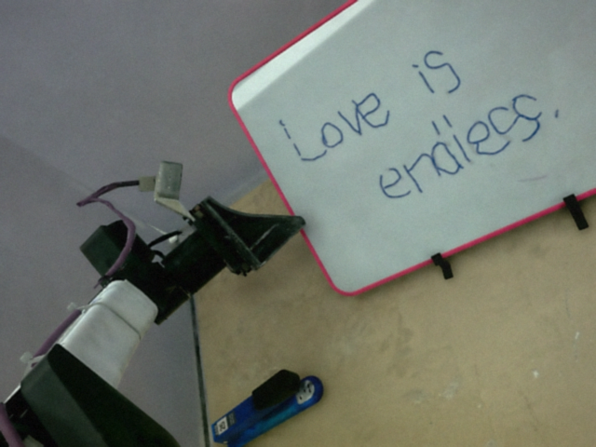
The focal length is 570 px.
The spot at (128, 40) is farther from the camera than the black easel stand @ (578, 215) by 16.4 centimetres.
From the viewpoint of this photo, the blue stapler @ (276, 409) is 70.3 centimetres away.
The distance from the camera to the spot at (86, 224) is 87.2 centimetres.
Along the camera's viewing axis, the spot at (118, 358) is 44.3 centimetres out.
